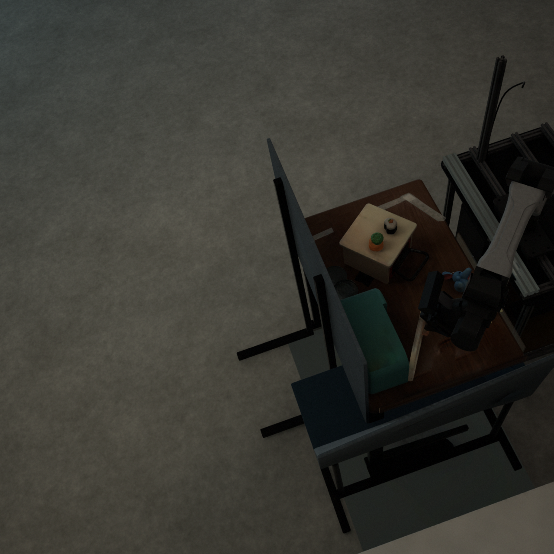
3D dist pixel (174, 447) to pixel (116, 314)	61cm.
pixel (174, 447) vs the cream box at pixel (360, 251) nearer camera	The cream box at pixel (360, 251).
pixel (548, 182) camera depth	120cm.
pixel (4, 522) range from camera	213cm.
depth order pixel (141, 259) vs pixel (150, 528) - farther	Pixel (141, 259).
